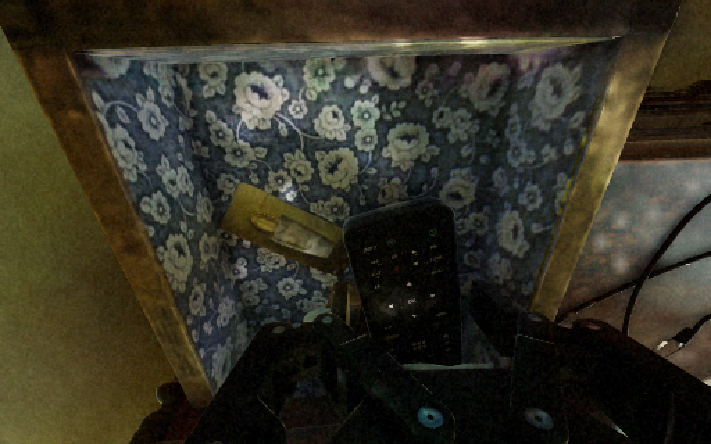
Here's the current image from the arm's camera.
* **depth reading for the black cable at (656, 258):** 23.1 cm
* **measured distance the black cable at (656, 258) to the yellow packet at (325, 243):** 26.8 cm
* **farther from viewpoint the yellow packet at (325, 243) vs the spot at (660, 396):** the yellow packet at (325, 243)
